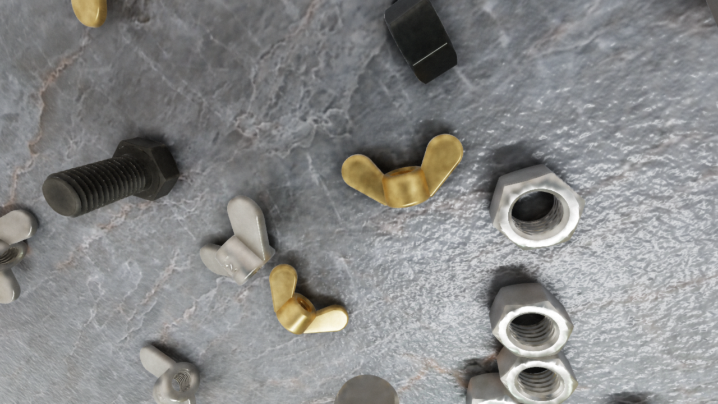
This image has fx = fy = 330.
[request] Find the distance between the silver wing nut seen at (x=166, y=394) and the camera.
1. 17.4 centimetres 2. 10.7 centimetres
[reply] 1. 17.4 centimetres
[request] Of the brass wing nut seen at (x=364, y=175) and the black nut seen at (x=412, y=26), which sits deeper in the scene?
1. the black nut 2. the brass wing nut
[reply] 2. the brass wing nut
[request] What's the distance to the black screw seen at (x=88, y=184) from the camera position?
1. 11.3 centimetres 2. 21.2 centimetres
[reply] 1. 11.3 centimetres
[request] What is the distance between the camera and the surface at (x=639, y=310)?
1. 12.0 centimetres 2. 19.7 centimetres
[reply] 1. 12.0 centimetres
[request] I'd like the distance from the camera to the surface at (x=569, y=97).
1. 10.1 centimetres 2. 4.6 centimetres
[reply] 1. 10.1 centimetres
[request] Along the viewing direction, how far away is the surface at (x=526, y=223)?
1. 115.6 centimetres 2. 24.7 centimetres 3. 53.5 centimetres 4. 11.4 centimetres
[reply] 4. 11.4 centimetres
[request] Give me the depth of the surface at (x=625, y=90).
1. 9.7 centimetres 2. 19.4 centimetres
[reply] 1. 9.7 centimetres
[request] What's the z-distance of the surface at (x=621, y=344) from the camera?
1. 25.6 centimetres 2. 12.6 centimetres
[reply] 2. 12.6 centimetres
